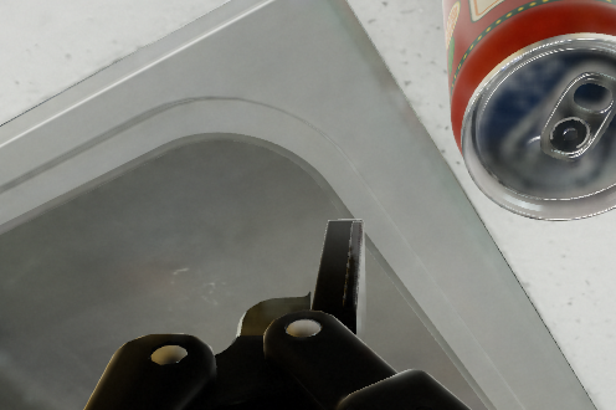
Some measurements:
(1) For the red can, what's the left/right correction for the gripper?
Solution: Right 0.4 inches
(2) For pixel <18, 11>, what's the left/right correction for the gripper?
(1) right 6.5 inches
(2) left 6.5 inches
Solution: (2)
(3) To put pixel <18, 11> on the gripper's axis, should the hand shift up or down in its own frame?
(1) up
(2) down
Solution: (1)
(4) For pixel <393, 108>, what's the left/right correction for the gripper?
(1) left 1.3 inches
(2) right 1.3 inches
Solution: (1)
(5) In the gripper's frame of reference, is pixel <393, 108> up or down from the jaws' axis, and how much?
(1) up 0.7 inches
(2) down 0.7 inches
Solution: (2)
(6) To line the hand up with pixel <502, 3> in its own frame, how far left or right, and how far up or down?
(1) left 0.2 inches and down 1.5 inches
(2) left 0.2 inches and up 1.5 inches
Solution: (2)
